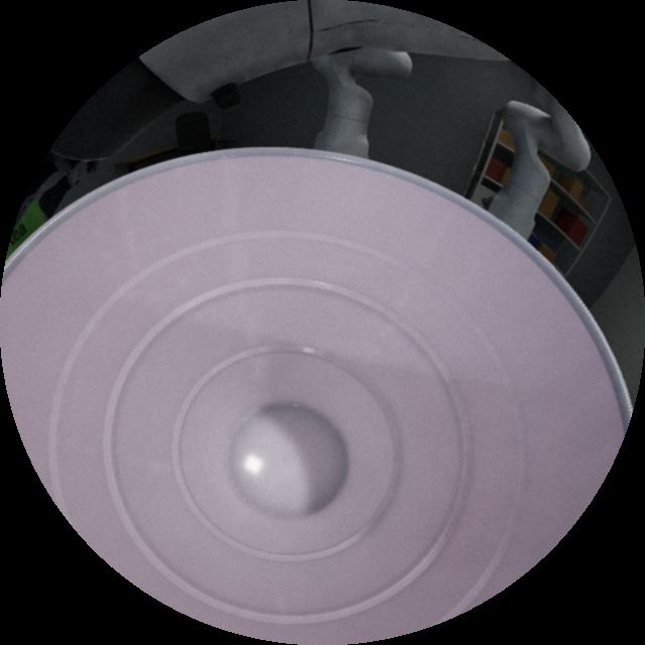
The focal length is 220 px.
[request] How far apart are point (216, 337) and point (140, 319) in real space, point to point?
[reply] It comes to 0.026 metres.
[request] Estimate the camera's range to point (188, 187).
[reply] Around 0.034 metres.
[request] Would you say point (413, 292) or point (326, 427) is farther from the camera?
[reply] Probably point (326, 427).
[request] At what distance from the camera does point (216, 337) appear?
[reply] Around 0.062 metres.
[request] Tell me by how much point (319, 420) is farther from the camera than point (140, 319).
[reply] Depth difference is 0.070 metres.
